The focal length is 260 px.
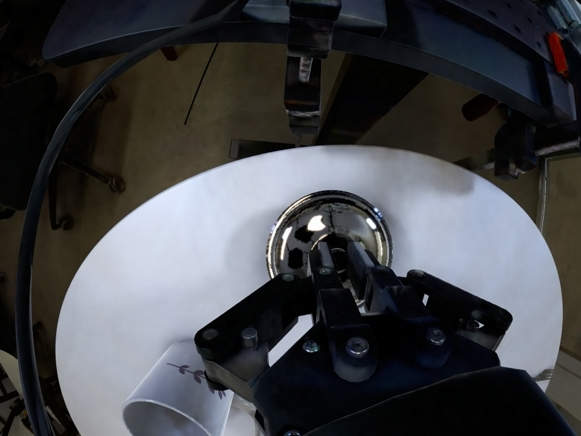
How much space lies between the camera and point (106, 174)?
3.043ft

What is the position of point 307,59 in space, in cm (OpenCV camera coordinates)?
(0.8, -7.5, 10.5)

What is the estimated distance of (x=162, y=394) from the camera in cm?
13.3

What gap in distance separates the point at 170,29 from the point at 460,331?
202 millimetres

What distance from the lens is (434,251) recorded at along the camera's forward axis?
0.223 meters

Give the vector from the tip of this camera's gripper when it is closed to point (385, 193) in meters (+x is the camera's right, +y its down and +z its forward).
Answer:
(0.055, -0.047, 0.053)

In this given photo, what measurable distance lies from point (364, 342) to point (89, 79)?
1.546 m

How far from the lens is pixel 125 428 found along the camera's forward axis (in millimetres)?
227

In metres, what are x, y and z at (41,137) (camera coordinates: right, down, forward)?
(-0.803, -0.259, 0.514)

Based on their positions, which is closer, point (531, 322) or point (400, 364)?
point (400, 364)

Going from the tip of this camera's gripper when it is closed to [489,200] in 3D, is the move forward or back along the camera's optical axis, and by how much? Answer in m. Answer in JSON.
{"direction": "forward", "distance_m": 0.056}

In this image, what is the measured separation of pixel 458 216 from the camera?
0.222m

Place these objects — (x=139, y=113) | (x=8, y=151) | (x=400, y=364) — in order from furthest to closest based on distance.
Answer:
(x=139, y=113) > (x=8, y=151) > (x=400, y=364)

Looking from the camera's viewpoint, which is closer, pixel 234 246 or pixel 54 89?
pixel 234 246

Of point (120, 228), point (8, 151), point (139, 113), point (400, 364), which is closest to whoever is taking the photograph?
point (400, 364)

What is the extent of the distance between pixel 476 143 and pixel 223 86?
1173 millimetres

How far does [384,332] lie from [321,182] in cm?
15.5

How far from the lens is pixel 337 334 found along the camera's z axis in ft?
0.227

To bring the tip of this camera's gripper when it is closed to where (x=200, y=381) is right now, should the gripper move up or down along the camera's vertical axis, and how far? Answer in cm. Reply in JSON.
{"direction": "down", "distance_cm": 10.4}

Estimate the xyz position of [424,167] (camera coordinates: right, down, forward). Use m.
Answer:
(0.128, -0.048, 0.219)

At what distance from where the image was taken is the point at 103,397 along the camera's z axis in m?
0.224

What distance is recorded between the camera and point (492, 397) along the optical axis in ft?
0.081

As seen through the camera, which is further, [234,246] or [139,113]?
[139,113]

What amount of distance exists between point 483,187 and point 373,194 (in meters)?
0.136

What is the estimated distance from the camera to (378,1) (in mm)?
89

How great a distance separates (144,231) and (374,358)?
8.94 inches

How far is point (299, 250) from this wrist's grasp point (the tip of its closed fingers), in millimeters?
25
